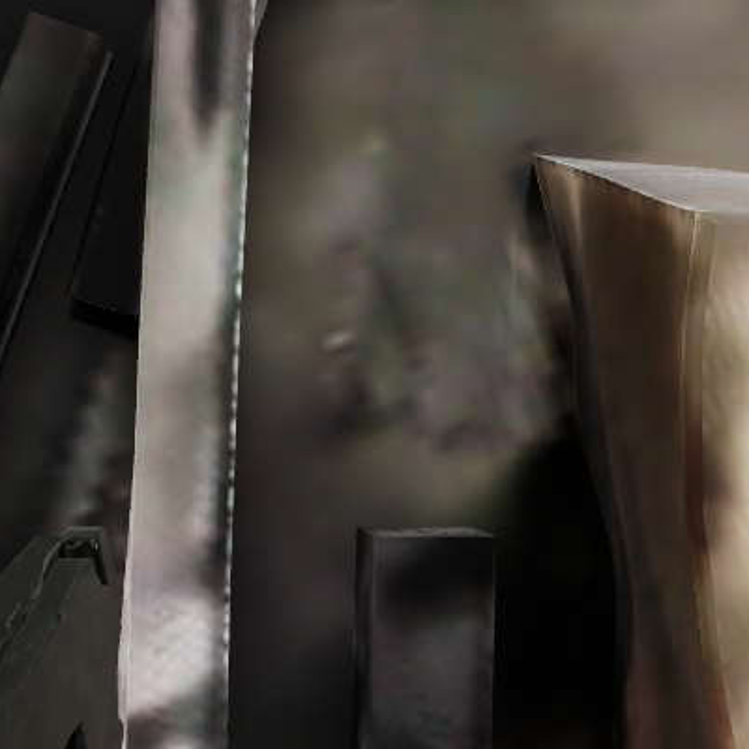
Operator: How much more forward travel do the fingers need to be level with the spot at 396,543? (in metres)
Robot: 0.117 metres
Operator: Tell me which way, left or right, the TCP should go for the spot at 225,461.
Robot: left
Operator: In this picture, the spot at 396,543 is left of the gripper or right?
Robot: left
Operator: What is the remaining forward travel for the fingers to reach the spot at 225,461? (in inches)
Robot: 4.4 inches
